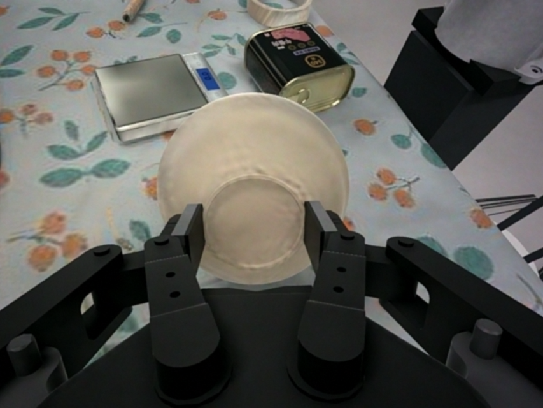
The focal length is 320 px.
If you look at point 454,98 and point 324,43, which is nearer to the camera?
point 324,43

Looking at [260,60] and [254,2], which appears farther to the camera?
[254,2]

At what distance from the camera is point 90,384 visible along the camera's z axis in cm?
5.8

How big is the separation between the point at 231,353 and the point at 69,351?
5.0 cm

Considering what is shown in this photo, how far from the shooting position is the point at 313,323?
0.202 ft

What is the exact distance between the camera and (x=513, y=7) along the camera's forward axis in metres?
0.379

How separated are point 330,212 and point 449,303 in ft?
0.227

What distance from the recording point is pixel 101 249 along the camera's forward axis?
0.101 meters

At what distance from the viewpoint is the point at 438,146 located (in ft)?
1.769

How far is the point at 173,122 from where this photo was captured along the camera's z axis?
1.067 ft

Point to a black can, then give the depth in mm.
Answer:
[317,65], 327 mm

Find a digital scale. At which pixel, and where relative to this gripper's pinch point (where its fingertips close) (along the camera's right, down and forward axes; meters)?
(133, 95), offset (-0.137, -0.124, 0.176)

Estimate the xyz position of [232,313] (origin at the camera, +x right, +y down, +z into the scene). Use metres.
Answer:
(-0.010, 0.027, 0.077)

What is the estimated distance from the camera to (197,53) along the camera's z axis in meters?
0.385

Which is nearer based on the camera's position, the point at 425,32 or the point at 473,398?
the point at 473,398

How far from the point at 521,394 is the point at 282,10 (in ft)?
1.570

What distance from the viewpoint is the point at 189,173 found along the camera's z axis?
0.510ft

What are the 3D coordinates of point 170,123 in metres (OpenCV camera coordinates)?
(-0.105, -0.083, 0.324)

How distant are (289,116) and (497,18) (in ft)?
1.276
